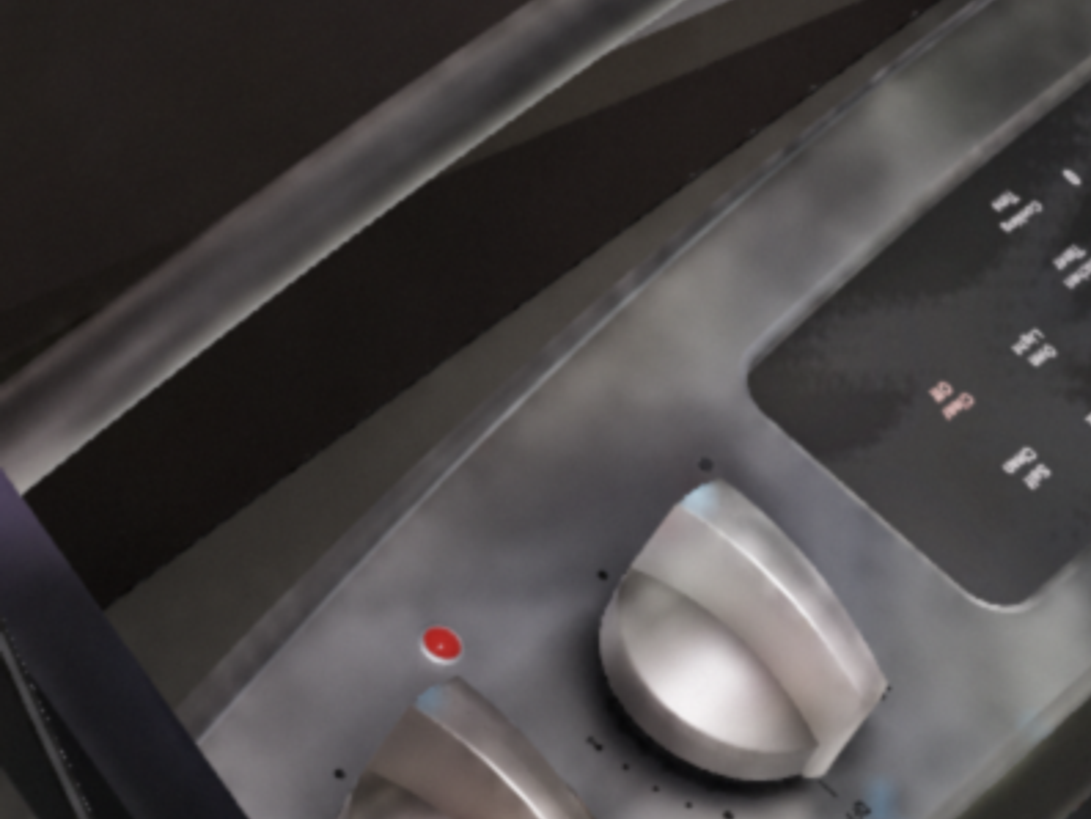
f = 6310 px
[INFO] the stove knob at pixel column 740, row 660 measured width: 2.1in
